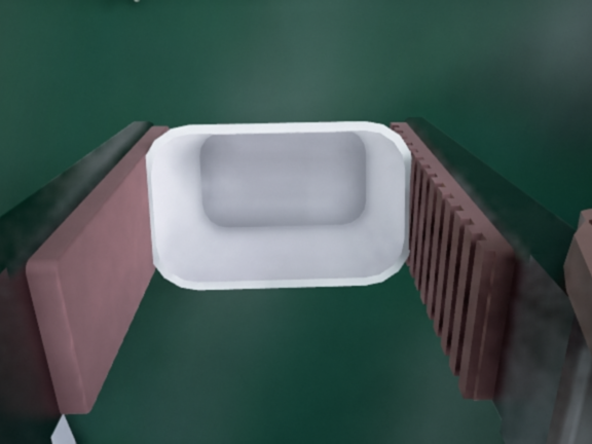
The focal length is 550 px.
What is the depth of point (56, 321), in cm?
5.6
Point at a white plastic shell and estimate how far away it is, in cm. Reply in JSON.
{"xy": [201, 238], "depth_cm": 11.7}
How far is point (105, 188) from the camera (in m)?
0.07
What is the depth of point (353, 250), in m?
0.11
